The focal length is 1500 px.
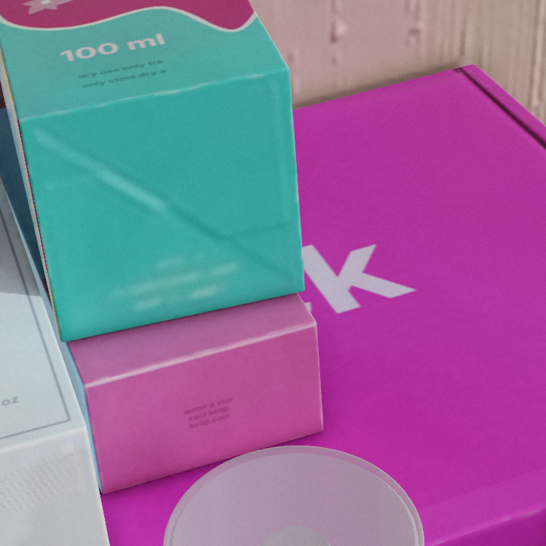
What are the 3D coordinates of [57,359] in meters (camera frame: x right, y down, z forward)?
(-0.050, 0.020, 0.347)

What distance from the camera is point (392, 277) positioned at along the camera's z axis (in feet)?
1.481

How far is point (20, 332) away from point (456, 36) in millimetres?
261

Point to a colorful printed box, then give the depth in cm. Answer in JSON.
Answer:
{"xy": [158, 166], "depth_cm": 35.4}

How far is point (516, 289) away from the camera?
0.442 meters

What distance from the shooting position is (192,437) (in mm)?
382

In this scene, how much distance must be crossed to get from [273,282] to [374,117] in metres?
0.165

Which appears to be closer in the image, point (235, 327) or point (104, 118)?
point (104, 118)

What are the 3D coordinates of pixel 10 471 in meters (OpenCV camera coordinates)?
(-0.057, 0.043, 0.326)

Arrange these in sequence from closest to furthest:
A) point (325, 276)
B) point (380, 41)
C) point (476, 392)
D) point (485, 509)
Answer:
1. point (485, 509)
2. point (476, 392)
3. point (325, 276)
4. point (380, 41)

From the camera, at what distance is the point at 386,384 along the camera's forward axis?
0.411 meters

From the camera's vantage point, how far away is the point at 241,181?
0.362 meters

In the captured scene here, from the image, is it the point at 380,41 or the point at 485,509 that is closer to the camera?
the point at 485,509

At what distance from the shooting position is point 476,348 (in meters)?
0.420

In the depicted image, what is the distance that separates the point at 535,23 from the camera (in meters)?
0.569

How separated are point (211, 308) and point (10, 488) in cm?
7.7

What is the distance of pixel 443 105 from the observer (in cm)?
53.5
